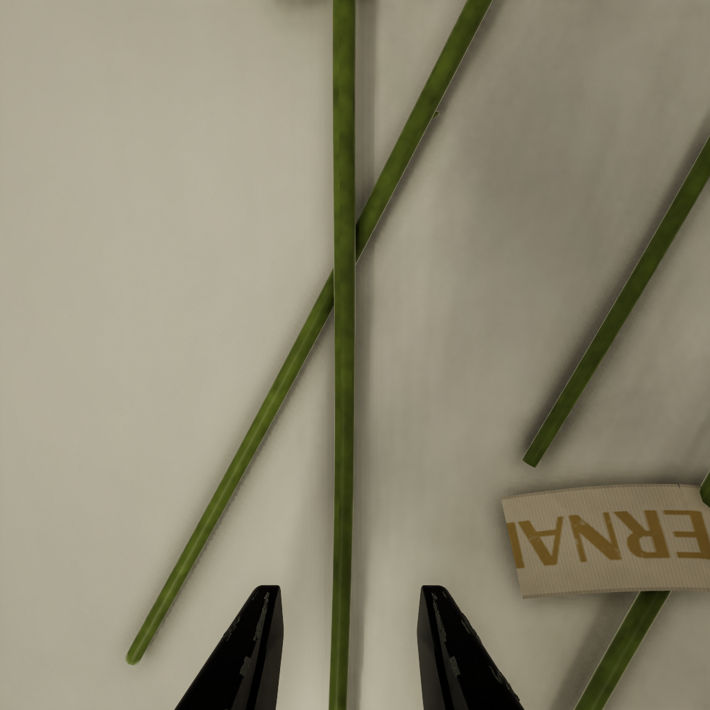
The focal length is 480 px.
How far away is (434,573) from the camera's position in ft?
0.437

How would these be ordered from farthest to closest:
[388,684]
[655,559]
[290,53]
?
[290,53] > [388,684] > [655,559]

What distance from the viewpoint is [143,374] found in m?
0.154

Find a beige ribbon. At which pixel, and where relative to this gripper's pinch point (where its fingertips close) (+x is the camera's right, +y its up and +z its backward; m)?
[592, 544], offset (0.056, 0.004, -0.019)

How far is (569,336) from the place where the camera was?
0.134 metres

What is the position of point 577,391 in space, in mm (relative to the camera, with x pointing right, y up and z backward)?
(58, -10, -125)

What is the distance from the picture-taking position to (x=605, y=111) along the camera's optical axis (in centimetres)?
13.9

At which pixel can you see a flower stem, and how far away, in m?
[347, 411], 0.123 m

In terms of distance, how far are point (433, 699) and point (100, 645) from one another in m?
0.120

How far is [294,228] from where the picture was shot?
0.151 meters

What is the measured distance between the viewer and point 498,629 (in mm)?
129

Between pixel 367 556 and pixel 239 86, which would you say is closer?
pixel 367 556

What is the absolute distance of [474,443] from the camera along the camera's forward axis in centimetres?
13.5

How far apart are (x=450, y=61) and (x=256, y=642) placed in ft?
0.463

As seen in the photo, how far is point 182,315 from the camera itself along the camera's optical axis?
154mm

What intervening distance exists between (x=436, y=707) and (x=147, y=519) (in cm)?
10.8

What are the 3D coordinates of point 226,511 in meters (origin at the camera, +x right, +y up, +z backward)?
(-0.039, -0.047, -0.144)

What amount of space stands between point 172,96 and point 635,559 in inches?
7.57

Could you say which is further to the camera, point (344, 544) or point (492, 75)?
point (492, 75)
